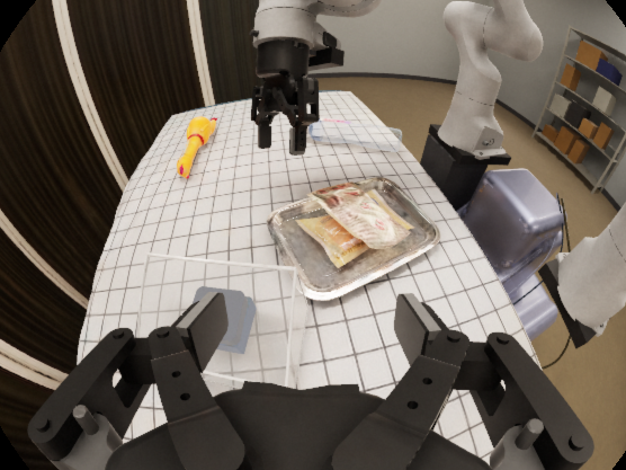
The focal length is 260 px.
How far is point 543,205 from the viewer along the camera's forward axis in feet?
1.375

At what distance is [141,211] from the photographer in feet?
1.517

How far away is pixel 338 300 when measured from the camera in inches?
13.17

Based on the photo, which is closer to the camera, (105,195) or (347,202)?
(347,202)

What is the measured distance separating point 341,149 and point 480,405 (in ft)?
1.913

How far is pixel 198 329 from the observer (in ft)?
0.294

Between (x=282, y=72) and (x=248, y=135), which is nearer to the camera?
(x=282, y=72)

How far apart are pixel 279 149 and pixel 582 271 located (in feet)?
2.207

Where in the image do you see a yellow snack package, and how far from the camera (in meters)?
(332, 238), 0.372 meters

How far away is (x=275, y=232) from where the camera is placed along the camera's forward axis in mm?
391

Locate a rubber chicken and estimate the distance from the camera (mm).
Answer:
(202, 132), 583 mm

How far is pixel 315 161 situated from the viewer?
0.547 m

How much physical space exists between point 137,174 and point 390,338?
27.11 inches

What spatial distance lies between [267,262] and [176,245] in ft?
0.566

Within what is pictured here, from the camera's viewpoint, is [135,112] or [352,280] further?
[135,112]

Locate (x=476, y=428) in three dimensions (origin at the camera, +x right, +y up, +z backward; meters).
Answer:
(0.199, -0.238, -0.203)

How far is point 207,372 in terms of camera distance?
22.9cm

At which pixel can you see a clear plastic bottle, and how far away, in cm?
(342, 132), 55.4 cm

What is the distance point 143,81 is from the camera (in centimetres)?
77.2

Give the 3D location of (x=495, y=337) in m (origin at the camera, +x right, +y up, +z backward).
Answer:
(0.064, -0.036, -0.068)
